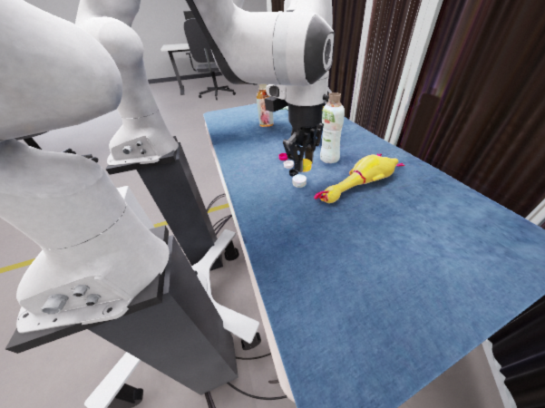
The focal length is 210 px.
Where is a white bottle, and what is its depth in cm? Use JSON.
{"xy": [334, 104], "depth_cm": 60.1}
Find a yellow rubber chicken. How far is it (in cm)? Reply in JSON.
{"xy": [369, 169], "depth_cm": 58.3}
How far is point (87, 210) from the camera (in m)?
0.282
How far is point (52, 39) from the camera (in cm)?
19.8
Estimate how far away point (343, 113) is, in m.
0.614
